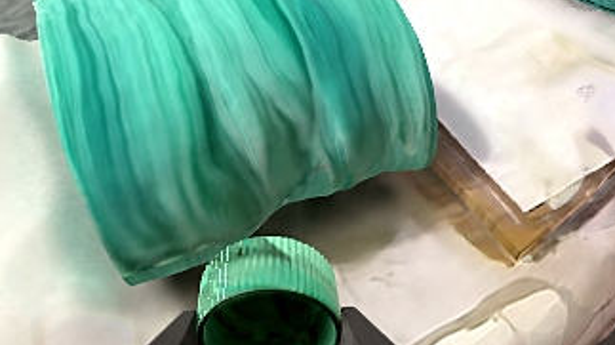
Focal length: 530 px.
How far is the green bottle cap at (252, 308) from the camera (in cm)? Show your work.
Physical span ≈ 2.9 cm
Edge pixels: (198, 308), (340, 308)
Apparent span = 340 - 198 = 142 px
Depth = focal length · physical span / apparent span = 530 · 2.9 / 142 = 10.8 cm
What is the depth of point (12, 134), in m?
0.21
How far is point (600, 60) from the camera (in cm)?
23.5
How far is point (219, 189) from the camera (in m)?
0.15
